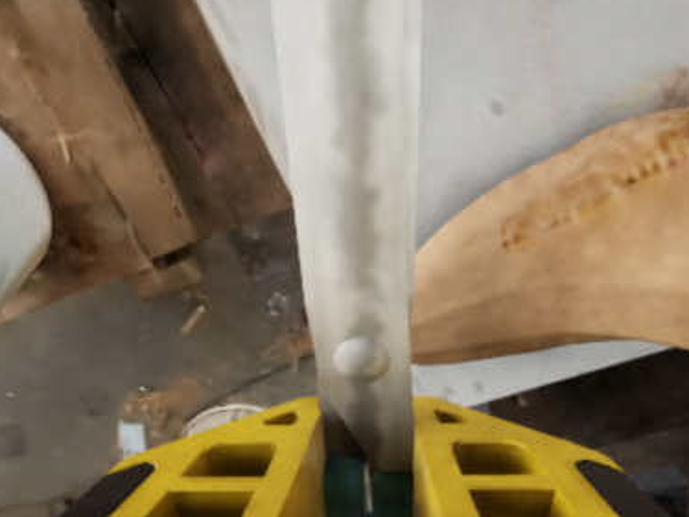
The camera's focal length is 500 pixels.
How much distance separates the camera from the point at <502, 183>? 17.5 centimetres
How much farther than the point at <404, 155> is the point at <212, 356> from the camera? 97.6 centimetres
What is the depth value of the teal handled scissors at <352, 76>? 5.8 centimetres
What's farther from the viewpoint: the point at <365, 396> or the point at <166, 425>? The point at <166, 425>
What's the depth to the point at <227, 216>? 46.0 centimetres
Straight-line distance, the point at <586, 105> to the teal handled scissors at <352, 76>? 14.1 centimetres
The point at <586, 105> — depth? 16.9 centimetres
